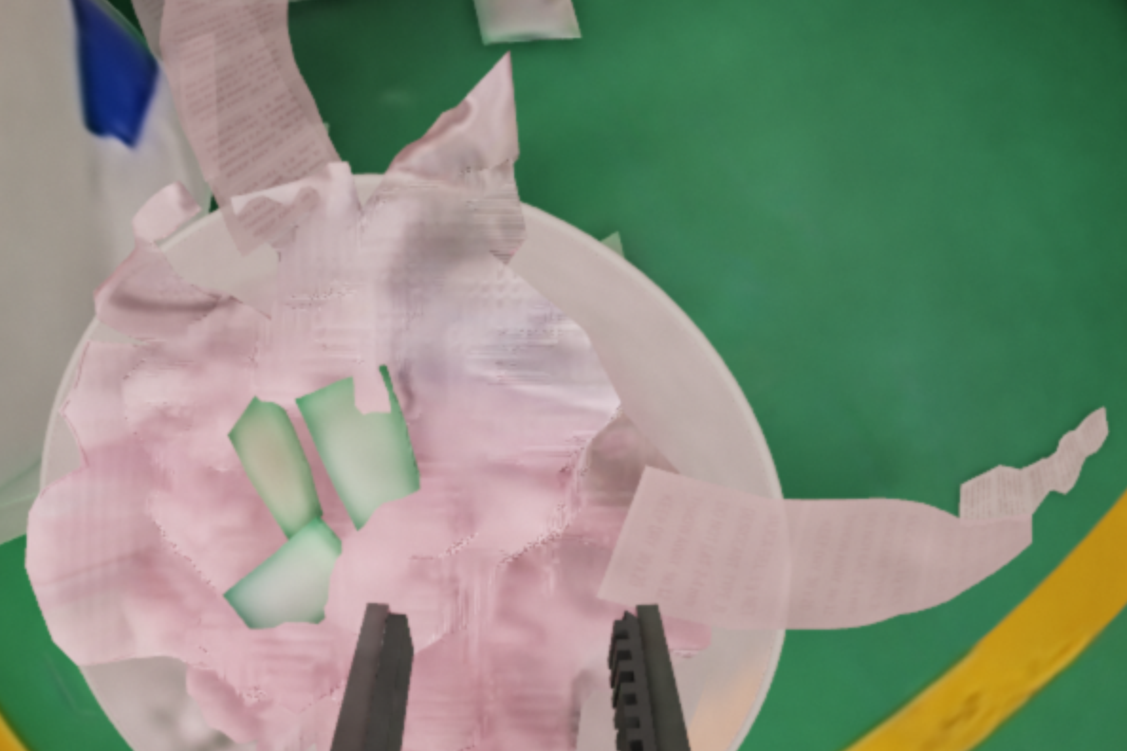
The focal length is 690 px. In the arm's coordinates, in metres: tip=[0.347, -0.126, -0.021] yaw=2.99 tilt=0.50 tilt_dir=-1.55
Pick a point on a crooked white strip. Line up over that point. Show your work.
Crooked white strip: at (1017, 486)
Spot straight below the gripper: (534, 542)
Error right in the image ≈ 0.178 m
Error up in the image ≈ -0.012 m (measured parallel to the ground, though from here the point appears above the landing spot)
Image right, in the arm's axes = (cos(yaw), sin(yaw)) = (cos(2.99), sin(2.99)) = (-0.989, 0.151)
Image up, in the arm's axes = (-sin(yaw), cos(yaw)) = (-0.151, -0.989)
Move = error right × image right + error up × image up = 0.178 × (-0.989, 0.151) + (-0.012) × (-0.151, -0.989) = (-0.174, 0.039) m
Target = tip + move = (0.347, -0.126) + (-0.174, 0.039) = (0.173, -0.087) m
Distance to move = √((-0.174)² + 0.039²) = 0.178 m
Lined up to begin with (within 0.02 m)? 0.178 ≥ 0.02, so no
